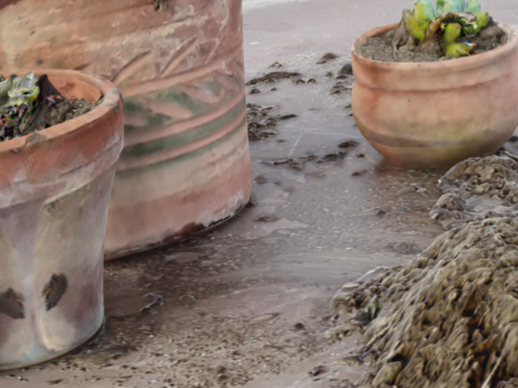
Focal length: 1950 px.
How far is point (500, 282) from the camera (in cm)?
75.9
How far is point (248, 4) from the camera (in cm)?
147.2
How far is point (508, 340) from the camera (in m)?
0.737
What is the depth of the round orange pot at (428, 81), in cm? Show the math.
Real size ≈ 8.8 cm
Edge pixels: (352, 86), (517, 64)
Apparent size = sqrt((517 - 352)^2 + (86 - 64)^2) = 166 px
Distance = focal length * real size / apparent size = 1950 * 8.8 / 166 = 103.4 cm
